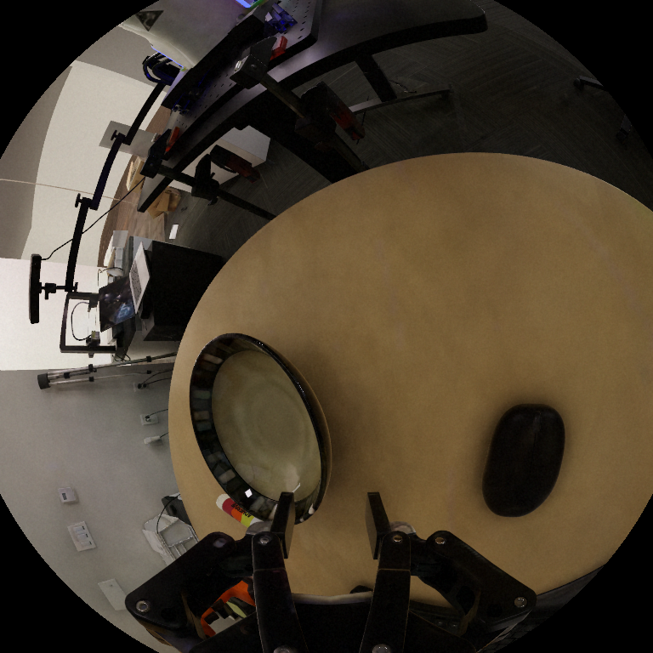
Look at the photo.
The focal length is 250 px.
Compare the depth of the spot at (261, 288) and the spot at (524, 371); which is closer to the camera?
the spot at (524, 371)
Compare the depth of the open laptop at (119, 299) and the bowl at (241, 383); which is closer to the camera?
the bowl
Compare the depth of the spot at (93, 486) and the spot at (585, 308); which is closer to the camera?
the spot at (585, 308)
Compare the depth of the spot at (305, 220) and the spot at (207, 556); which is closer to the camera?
the spot at (207, 556)
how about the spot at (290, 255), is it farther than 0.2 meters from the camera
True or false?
true
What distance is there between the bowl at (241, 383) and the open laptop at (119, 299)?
approximately 1.331 meters
